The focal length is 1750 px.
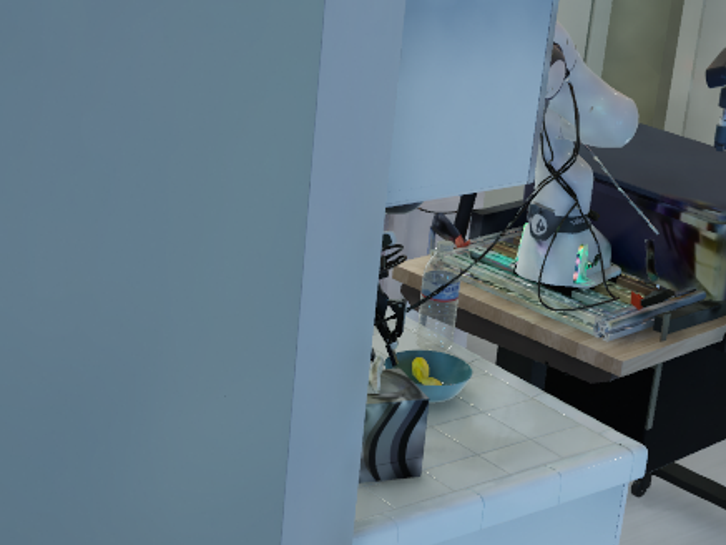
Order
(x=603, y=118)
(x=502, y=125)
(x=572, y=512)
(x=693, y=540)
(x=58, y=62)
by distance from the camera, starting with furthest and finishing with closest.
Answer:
(x=693, y=540)
(x=603, y=118)
(x=572, y=512)
(x=502, y=125)
(x=58, y=62)

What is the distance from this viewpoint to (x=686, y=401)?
12.008 feet

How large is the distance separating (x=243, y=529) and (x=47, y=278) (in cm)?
48.0

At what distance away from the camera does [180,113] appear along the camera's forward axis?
1.922 metres

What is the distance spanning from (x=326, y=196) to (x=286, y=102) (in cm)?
14.1

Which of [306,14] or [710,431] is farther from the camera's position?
[710,431]

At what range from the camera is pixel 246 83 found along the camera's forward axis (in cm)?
196.6

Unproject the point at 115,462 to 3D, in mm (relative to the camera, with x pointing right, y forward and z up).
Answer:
(-287, 2027, -221)

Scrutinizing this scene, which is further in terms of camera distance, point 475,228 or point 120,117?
point 475,228

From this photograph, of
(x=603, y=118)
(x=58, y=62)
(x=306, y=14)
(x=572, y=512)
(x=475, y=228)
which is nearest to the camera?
(x=58, y=62)

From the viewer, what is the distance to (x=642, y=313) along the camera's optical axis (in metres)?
3.336

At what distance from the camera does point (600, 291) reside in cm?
346.5

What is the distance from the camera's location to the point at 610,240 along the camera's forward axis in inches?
142.80

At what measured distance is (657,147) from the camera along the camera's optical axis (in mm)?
3823

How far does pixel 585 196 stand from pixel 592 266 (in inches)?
5.77

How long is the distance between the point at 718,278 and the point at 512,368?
44.3 cm

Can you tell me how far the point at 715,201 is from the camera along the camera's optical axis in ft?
11.417

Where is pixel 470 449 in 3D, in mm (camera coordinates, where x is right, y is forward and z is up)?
(166, 2676, -271)

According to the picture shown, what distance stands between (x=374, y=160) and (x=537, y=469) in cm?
71.3

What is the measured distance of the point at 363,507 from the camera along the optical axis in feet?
8.098

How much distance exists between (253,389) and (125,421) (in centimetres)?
18.0

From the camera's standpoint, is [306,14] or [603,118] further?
[603,118]

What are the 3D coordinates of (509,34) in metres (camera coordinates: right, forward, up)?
(0.188, 2.261, 0.307)
